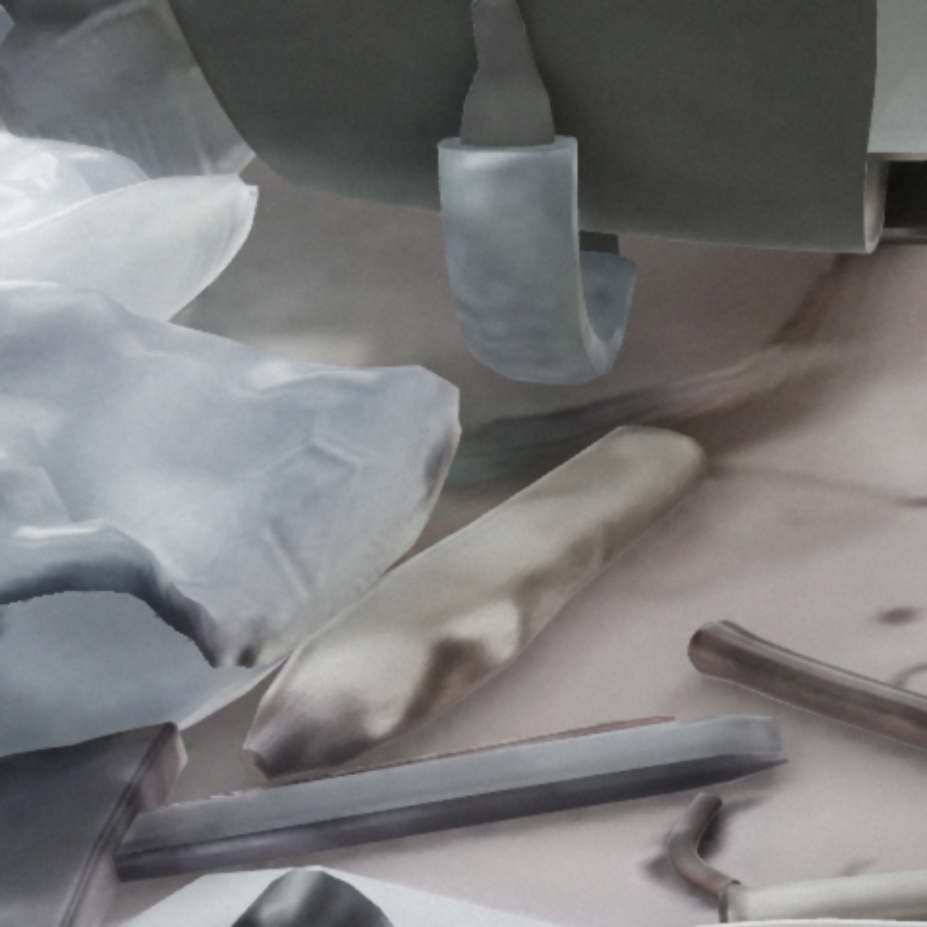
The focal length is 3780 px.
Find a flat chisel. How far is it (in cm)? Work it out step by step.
Pixel: (445, 783)
Endpoints: (118, 848), (783, 738)
Size in the image = √((783 - 118)² + (848 - 738)²) = 674 px
Actual size ≈ 11.1 cm
Distance from the camera = focal length · actual size / size in the image = 3780 · 11.1 / 674 = 62.3 cm
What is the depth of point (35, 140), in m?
0.853
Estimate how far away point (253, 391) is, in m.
0.676
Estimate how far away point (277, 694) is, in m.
0.643
